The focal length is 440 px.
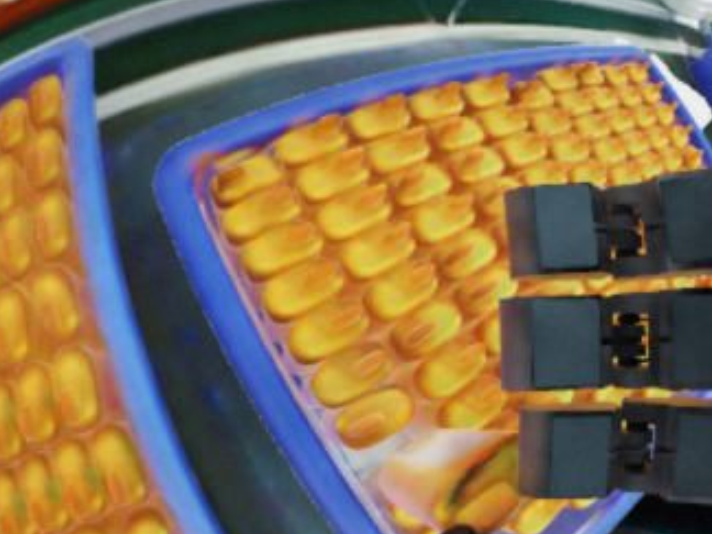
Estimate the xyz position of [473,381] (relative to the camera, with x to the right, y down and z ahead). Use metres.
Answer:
(0.059, 0.058, 0.210)

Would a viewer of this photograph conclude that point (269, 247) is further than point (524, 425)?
Yes

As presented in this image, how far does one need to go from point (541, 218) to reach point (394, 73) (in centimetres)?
18.8

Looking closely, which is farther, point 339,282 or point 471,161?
point 471,161

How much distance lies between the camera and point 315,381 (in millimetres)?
197

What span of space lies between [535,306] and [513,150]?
191 mm

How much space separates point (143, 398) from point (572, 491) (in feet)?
0.562

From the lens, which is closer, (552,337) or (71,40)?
(552,337)

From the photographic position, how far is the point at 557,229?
0.332ft

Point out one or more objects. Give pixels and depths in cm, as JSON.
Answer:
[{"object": "yellow-orange container", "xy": [321, 385], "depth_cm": 19.6}]

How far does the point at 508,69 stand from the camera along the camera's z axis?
28.3 cm

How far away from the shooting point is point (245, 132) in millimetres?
222

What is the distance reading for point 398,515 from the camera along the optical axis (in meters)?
0.183

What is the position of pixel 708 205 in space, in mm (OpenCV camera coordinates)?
(84, -19, 81)

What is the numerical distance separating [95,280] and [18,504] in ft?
0.387

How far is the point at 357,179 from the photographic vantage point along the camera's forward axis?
0.229m

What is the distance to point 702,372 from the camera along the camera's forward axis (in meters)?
0.078

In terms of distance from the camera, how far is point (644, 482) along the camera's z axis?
8.9 centimetres
